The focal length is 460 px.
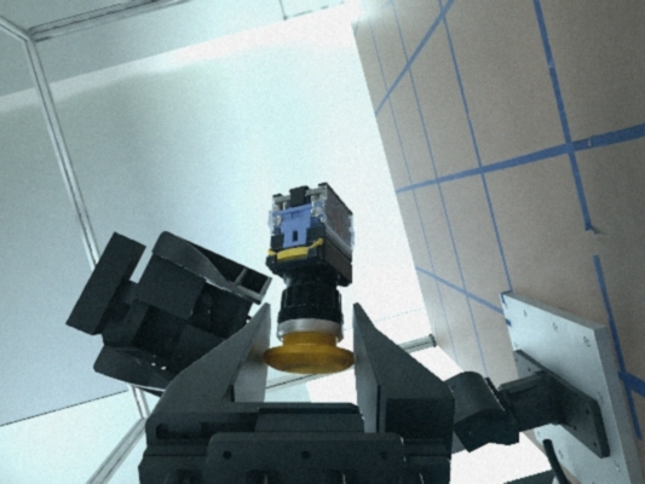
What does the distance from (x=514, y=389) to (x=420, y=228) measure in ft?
2.149

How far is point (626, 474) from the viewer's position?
49.9cm

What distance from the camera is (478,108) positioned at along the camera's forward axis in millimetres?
656

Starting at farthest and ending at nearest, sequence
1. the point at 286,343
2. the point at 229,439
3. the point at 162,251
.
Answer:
the point at 162,251
the point at 286,343
the point at 229,439

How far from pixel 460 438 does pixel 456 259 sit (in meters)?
0.451

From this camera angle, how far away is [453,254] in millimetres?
982

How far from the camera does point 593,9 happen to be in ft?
1.250

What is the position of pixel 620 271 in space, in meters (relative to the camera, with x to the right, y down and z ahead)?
(0.283, 0.028, 0.440)

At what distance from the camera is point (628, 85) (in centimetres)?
36.6

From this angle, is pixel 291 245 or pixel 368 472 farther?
pixel 291 245

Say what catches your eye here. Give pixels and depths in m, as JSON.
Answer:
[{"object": "yellow button", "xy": [318, 222], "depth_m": 0.203}]

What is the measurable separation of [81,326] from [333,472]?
0.359 m

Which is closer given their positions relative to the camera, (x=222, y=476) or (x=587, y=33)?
(x=222, y=476)

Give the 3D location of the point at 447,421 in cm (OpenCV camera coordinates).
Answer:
(3.6, 5.3, 13.6)

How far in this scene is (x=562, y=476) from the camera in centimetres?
62.1

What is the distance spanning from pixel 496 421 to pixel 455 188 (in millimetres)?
427

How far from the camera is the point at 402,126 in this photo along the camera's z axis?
1114mm

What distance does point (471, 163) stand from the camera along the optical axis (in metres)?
0.740
